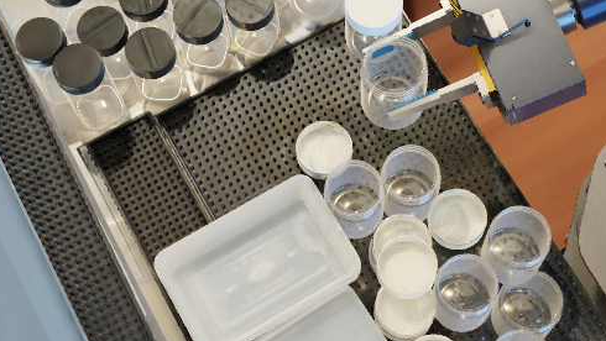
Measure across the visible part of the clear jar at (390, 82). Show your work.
True span ≈ 6.0 cm
Endpoints: (361, 82), (427, 82)
Apparent span = 427 - 361 = 66 px
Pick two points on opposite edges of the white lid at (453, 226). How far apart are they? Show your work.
True span ≈ 6.4 cm
Endpoints: (444, 246), (471, 192)
Apparent span = √((471 - 444)² + (246 - 192)²) = 60 px
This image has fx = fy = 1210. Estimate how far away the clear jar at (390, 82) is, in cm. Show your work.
Depth = focal length · true span / apparent span = 1210 · 6.0 / 66 = 110.0 cm
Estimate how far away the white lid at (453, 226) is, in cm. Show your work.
Depth = focal length · true span / apparent span = 1210 · 6.4 / 60 = 129.1 cm
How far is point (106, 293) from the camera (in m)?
1.122
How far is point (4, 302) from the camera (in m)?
0.871
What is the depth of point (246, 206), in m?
1.249
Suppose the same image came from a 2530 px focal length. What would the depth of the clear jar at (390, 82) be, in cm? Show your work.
Depth = focal length · true span / apparent span = 2530 · 6.0 / 66 = 230.0 cm
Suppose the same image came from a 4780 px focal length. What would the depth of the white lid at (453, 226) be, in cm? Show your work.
Depth = focal length · true span / apparent span = 4780 · 6.4 / 60 = 509.9 cm
